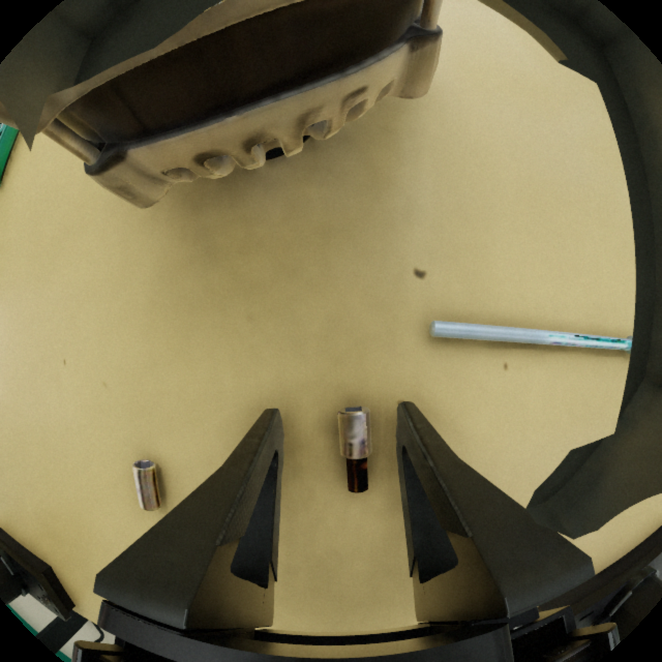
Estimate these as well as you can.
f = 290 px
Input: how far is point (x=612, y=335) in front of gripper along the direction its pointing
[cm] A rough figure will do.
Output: 2 cm
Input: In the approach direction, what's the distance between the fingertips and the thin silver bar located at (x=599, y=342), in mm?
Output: 13 mm
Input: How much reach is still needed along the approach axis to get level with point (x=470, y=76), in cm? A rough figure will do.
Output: 12 cm
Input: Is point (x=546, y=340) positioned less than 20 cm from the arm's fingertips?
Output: yes
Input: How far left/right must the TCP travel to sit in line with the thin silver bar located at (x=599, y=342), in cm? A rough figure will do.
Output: right: 13 cm
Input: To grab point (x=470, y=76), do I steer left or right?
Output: right
